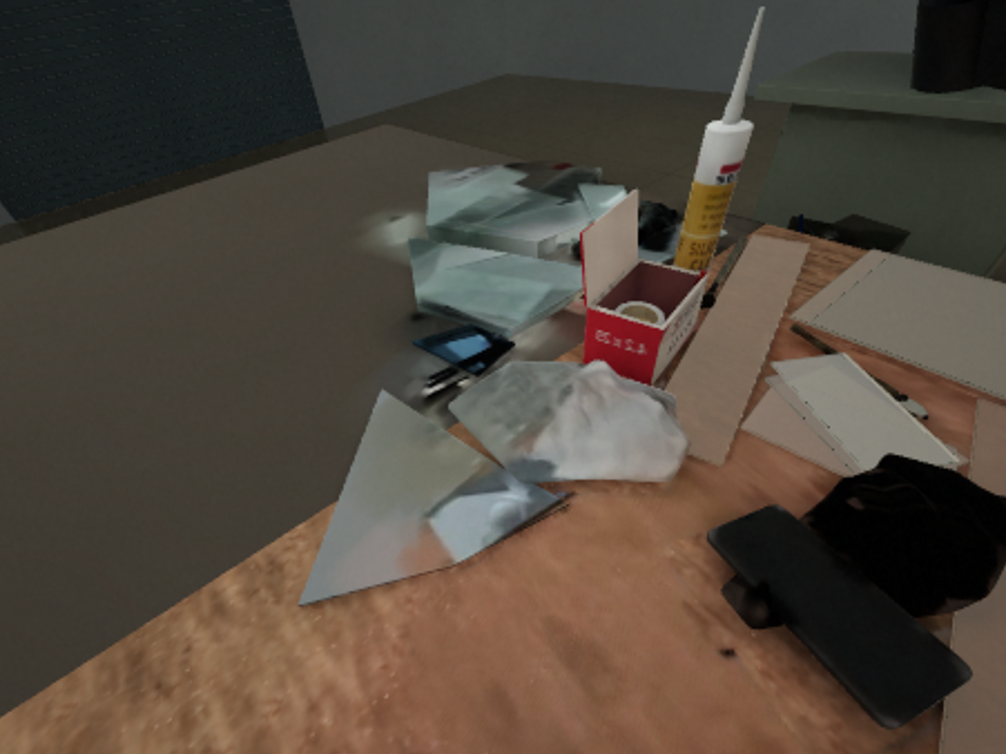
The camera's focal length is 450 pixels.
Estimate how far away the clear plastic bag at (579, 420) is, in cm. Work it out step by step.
Real size ≈ 22.5 cm
Endpoints: (461, 423), (677, 419)
Apparent size = sqrt((677 - 461)^2 + (423 - 419)^2) = 216 px
Distance = focal length * real size / apparent size = 450 * 22.5 / 216 = 46.9 cm
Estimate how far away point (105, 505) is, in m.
0.504
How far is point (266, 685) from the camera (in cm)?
35.3
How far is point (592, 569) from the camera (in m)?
0.387
